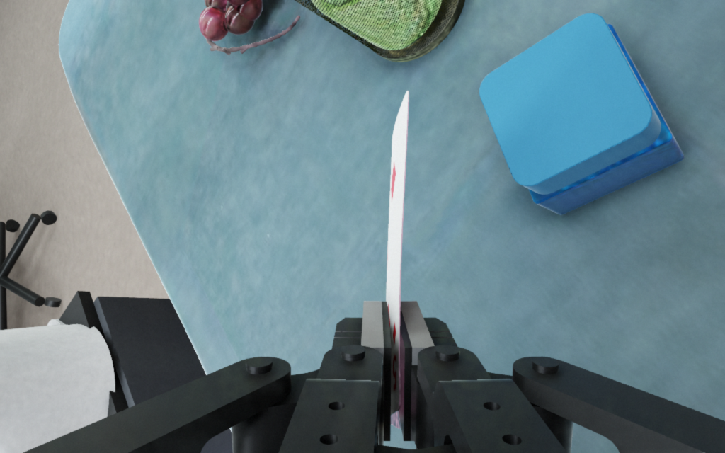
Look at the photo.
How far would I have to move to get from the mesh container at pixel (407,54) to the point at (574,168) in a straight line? 16.8 centimeters
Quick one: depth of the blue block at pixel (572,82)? 23.4 centimeters
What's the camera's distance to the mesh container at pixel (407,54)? 36.1 centimeters
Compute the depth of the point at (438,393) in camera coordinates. 9.0 centimeters
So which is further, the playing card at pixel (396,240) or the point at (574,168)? The point at (574,168)
